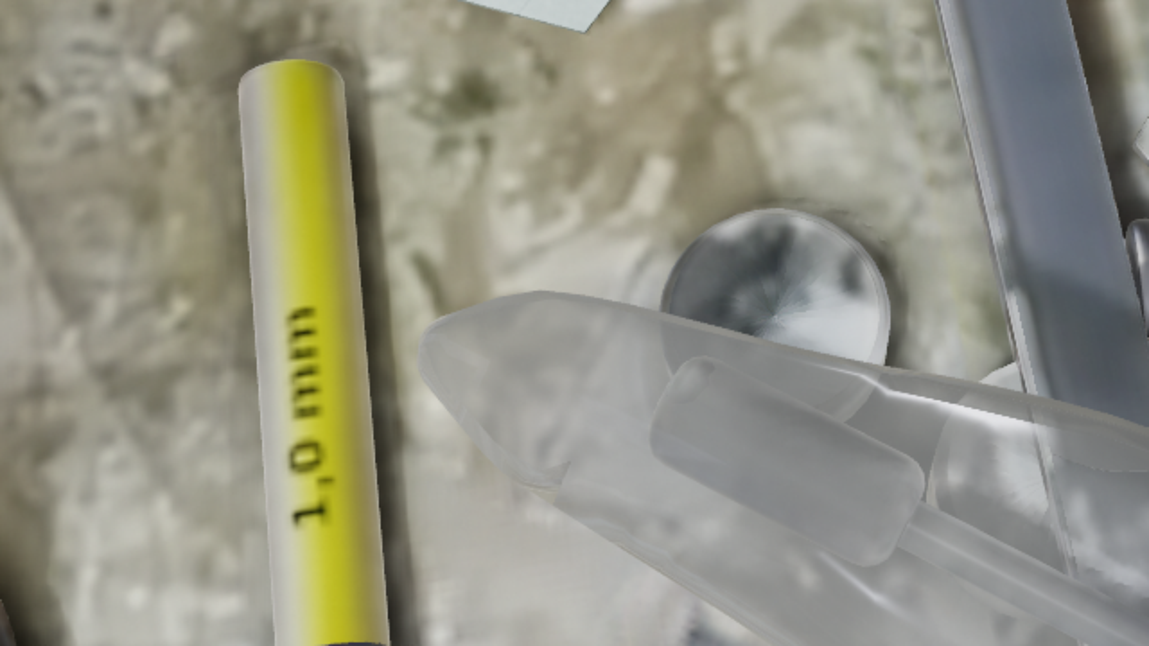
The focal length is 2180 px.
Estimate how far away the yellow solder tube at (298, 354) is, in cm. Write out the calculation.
Actual size: about 1.4 cm
Endpoints: (257, 358), (365, 350)
Apparent size = sqrt((365 - 257)^2 + (358 - 350)^2) = 108 px
Depth = focal length * actual size / apparent size = 2180 * 1.4 / 108 = 28.3 cm
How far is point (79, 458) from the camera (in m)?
0.29
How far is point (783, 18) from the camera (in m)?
0.30
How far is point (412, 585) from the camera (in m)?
0.28
